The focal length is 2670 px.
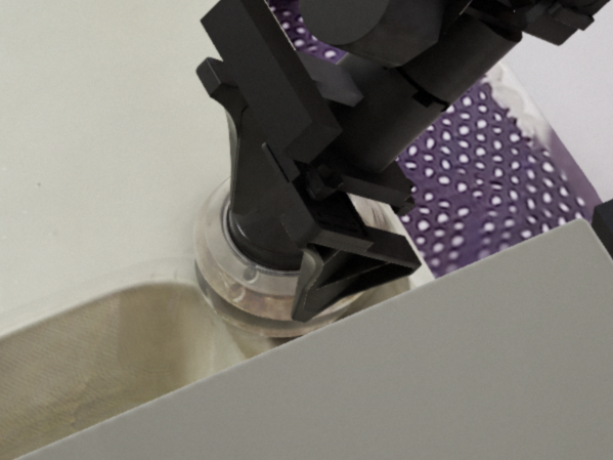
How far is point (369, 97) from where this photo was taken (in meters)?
1.35

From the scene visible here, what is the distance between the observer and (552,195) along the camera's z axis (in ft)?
9.51

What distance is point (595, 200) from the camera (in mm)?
2898

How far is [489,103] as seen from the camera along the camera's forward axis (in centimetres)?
296.4

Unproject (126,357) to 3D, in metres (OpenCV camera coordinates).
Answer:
(-0.118, 0.083, 1.751)

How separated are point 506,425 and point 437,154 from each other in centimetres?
216.2

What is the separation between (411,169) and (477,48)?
1579mm

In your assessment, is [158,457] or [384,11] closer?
[158,457]

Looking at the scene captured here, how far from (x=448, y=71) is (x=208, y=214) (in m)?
0.38

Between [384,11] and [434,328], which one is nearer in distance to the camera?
[434,328]

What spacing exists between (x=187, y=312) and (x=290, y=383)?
957 millimetres

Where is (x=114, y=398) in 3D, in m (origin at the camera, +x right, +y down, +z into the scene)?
(-0.127, 0.111, 1.761)

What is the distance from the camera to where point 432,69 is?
4.407 ft

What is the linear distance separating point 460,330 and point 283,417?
0.06 metres

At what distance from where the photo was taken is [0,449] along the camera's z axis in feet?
5.72

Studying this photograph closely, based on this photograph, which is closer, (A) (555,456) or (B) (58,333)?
(A) (555,456)

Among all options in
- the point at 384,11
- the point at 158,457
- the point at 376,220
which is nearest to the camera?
the point at 158,457

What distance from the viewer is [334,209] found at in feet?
4.48

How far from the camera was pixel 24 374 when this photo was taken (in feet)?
5.65

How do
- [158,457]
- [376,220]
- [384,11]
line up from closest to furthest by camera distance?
[158,457], [384,11], [376,220]

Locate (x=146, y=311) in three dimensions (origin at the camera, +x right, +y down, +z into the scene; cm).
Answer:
(-10.4, 5.3, 173.2)

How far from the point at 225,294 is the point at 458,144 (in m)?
1.29

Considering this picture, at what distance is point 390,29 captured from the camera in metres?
1.28
